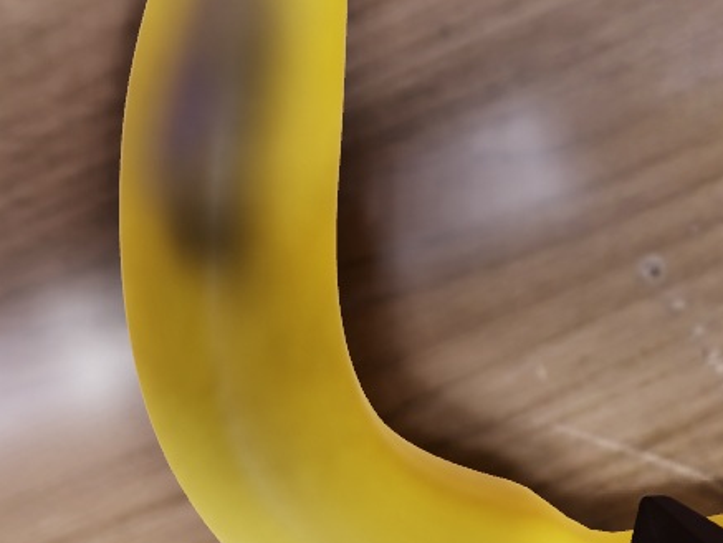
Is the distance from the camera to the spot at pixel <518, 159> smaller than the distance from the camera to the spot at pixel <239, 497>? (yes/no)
No
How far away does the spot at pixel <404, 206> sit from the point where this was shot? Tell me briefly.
Approximately 19.5 cm.
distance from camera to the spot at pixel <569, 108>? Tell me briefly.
The depth is 19.4 cm.
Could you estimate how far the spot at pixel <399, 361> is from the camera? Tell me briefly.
That's 20.3 cm.
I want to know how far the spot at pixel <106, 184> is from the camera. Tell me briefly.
I'd estimate 18.8 cm.
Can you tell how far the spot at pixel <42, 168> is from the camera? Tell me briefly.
That's 18.6 cm.
